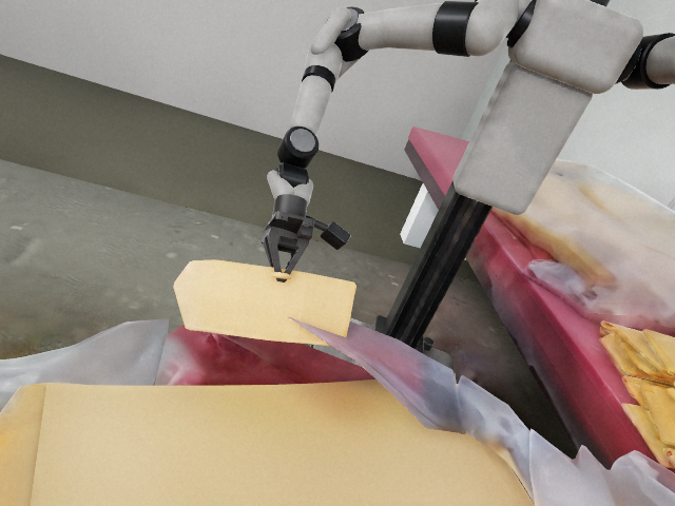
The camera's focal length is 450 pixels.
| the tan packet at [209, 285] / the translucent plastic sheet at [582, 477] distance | 62.6 centimetres |
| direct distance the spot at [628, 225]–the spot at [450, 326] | 88.3 centimetres |
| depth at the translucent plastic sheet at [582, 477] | 66.8 centimetres |
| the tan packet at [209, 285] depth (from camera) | 70.7 centimetres |
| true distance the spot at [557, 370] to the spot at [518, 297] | 24.1 centimetres |
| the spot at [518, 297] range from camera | 120.6 centimetres |
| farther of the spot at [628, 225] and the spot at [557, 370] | the spot at [628, 225] |
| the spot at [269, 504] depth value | 51.1 centimetres |
